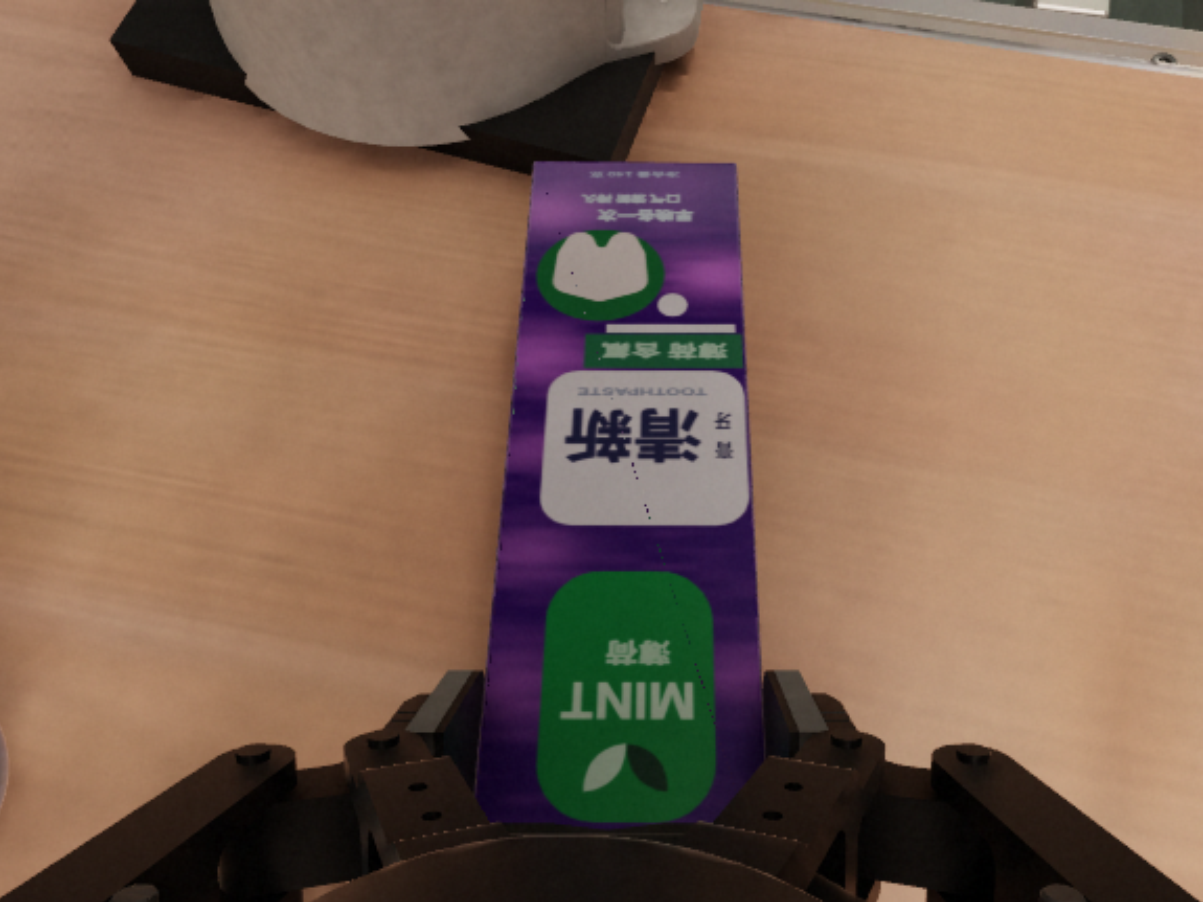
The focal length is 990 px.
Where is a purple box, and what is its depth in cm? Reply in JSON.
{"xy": [630, 411], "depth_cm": 22.8}
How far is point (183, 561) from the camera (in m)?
0.273
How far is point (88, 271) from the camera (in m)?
0.308
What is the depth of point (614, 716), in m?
0.193
